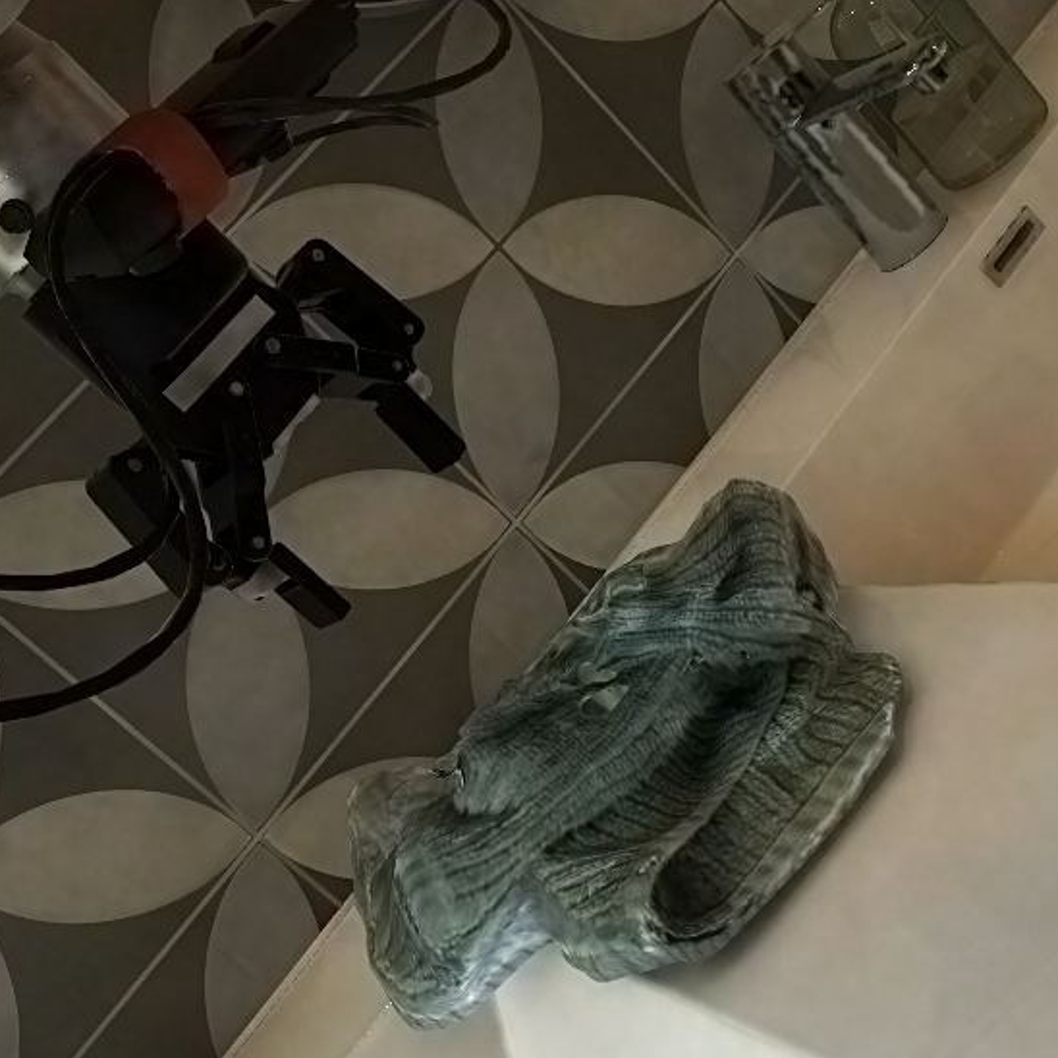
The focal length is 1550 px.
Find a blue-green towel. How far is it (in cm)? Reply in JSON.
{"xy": [504, 858], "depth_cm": 60.4}
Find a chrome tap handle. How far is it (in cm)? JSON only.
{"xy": [765, 78], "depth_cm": 86.9}
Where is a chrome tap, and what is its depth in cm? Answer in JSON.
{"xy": [871, 213], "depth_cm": 89.9}
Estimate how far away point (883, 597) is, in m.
0.642
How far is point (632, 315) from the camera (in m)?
0.916
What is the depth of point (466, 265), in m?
0.876
